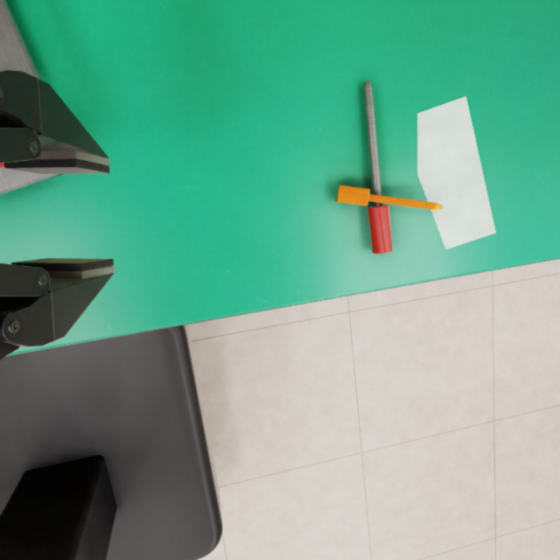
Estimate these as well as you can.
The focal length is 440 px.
Please report the left/right offset of the pin located at (377, 212) from the gripper. In centimeters, please. Leave out the unit. Positive means right.
Answer:
+12.8
Forward distance along the approach axis, fingertips to the spot at pixel (116, 20)? In centimeters, please. Leave out the unit.
Answer:
12.1
From the wrist camera, does the peg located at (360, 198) show up left or right of the gripper?
Answer:
right
How long is a straight line from the fingertips to the spot at pixel (545, 171)? In centimeters, please. Leave out the unit.
Answer:
34.7
How far ahead, along the approach direction, is the pin located at (377, 212) from the gripper fingers? In centimeters, please. Leave out the unit.
Answer:
16.7
how much left or right till im lined up with the spot at pixel (466, 199)
In centimeters, please. Leave out the unit. Positive means right.
Answer:
+19.9
The peg — how far ahead of the fingertips along the approach axis? In centimeters, please. Leave out the unit.
Answer:
16.1
The spot at pixel (466, 199): still ahead of the fingertips after they advance 50 cm in the direction they face? (yes/no)
Answer:
no
